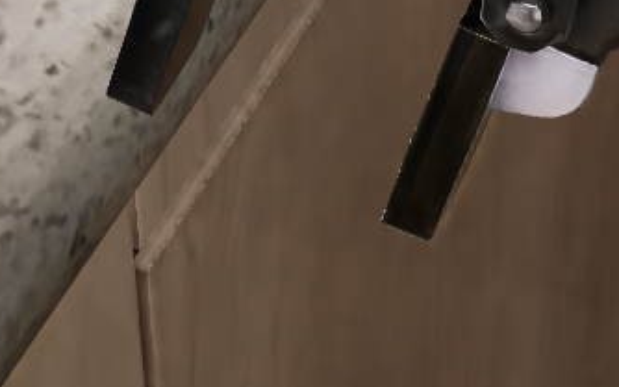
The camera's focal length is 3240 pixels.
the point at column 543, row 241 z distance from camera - 114 centimetres
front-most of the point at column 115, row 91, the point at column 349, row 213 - the point at column 115, row 91
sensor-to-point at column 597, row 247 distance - 123 centimetres
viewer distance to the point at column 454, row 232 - 102 centimetres
